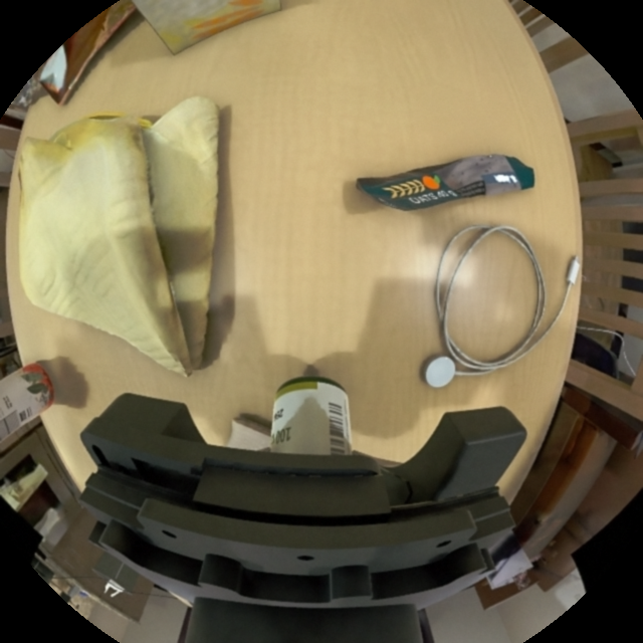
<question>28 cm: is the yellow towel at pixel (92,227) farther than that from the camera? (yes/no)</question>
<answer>no</answer>
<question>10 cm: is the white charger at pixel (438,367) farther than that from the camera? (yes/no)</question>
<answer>yes</answer>
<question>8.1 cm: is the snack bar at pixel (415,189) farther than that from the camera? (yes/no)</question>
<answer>yes</answer>
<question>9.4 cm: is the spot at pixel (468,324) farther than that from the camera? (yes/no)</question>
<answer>yes</answer>
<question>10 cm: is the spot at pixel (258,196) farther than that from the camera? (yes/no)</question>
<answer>yes</answer>
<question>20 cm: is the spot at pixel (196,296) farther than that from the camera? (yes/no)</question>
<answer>no</answer>
